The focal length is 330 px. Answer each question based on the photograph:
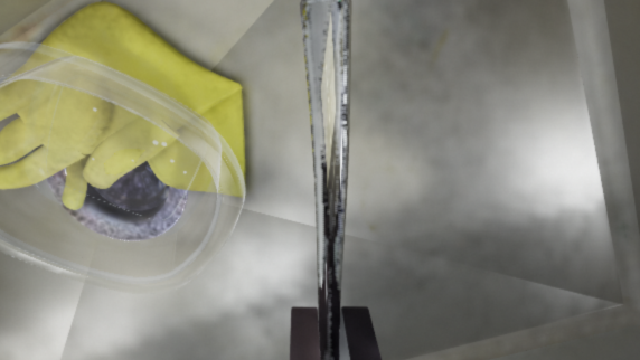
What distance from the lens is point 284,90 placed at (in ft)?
0.78

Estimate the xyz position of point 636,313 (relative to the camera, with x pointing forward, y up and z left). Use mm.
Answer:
(289, -107, -251)

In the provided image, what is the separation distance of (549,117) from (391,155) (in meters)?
0.10

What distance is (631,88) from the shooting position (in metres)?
0.20

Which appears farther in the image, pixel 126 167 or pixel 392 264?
pixel 392 264

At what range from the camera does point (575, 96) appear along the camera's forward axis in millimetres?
228

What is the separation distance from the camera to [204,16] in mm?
216

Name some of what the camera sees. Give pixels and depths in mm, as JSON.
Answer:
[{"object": "spoon", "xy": [335, 87], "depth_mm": 63}]

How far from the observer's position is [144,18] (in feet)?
0.70

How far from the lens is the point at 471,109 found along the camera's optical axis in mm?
235

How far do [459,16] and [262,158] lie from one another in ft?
0.53

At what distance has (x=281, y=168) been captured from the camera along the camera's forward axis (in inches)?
10.30

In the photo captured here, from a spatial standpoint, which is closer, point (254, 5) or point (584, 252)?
point (254, 5)

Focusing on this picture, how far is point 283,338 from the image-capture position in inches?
12.77

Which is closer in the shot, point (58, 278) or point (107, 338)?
point (58, 278)

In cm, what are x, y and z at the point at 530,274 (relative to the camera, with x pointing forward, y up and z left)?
(28.6, -7.6, -16.9)

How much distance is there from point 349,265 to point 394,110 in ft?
0.45

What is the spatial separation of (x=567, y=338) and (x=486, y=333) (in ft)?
0.20
